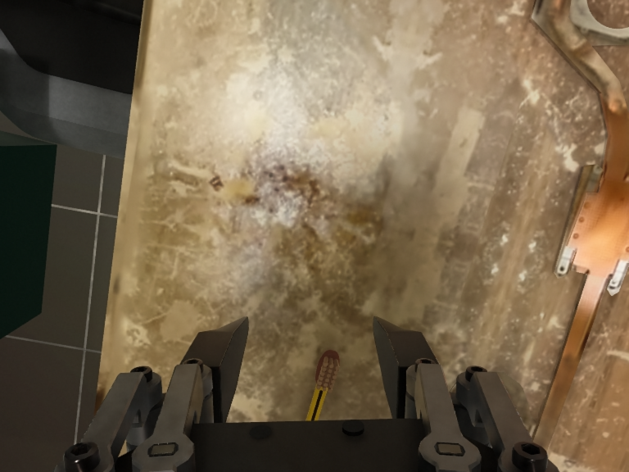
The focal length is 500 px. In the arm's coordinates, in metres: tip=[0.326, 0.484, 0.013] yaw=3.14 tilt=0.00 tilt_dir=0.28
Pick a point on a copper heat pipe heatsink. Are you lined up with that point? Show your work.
Copper heat pipe heatsink: at (609, 212)
Going straight down, the gripper lands at: (311, 283)
Offset right in the picture ≈ 0.146 m
Offset up in the picture ≈ 0.038 m
Picture right, in the arm's axes = (cos(yaw), sin(yaw)) = (cos(3.14), sin(3.14)) = (-1.000, 0.002)
Picture up, in the arm's axes = (-sin(yaw), cos(yaw)) = (-0.002, -1.000)
Move = offset right · picture right + offset up · picture up = 0.146 · (-1.000, 0.002) + 0.038 · (-0.002, -1.000) = (-0.146, -0.038) m
New position = tip + move = (0.326, 0.484) + (-0.146, -0.038) = (0.180, 0.446) m
Distance to move = √((-0.146)² + (-0.038)²) = 0.151 m
Lined up (within 0.02 m)? 0.151 ≥ 0.02, so no
